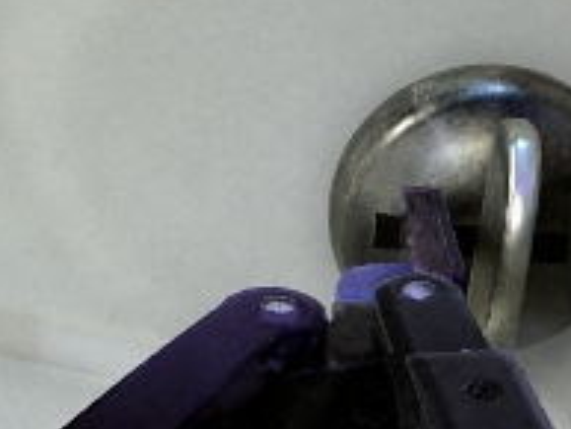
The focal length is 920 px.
Q: How far apart are the spot at pixel x=554, y=75 and the spot at pixel x=255, y=374 in real space, point to point? I need it in mm. Digits only.
A: 99
Q: Please compute the straight-line distance between the spot at pixel x=377, y=25 and the spot at pixel x=516, y=178. I need it in mm. Digits only.
A: 42
Q: How far back from the lens is the spot at pixel x=377, y=25? I need it in mm. Digits only.
A: 173
Q: Is it the spot at pixel x=255, y=374 or the spot at pixel x=516, y=178 that's closer to the camera?
A: spot at pixel x=255, y=374
Q: From the camera, how far is the spot at pixel x=371, y=167? I need it in mm. Digits only.
A: 174
Q: Please estimate how far the spot at pixel x=424, y=368 lies from the spot at pixel x=371, y=167. I need it in mm. Digits only.
A: 80
